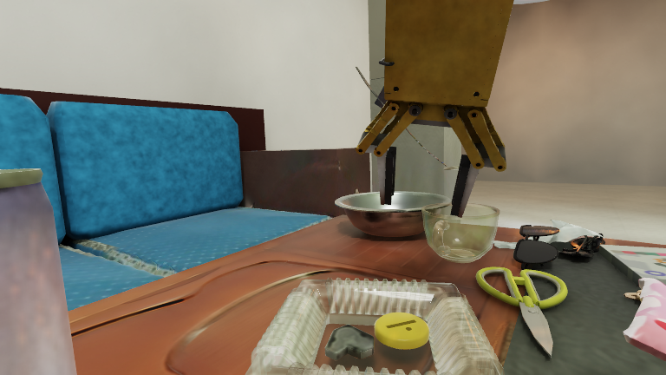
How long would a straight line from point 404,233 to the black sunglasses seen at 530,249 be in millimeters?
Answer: approx. 200 millimeters
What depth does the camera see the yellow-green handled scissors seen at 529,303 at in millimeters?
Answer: approx. 348 millimeters
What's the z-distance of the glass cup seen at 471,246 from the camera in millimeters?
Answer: approx. 466 millimeters
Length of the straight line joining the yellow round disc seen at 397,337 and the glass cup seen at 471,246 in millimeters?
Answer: approx. 240 millimeters
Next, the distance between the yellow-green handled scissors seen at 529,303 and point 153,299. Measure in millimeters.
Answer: approx. 428 millimeters
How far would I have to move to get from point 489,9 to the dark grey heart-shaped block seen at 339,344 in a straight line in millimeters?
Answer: approx. 267 millimeters
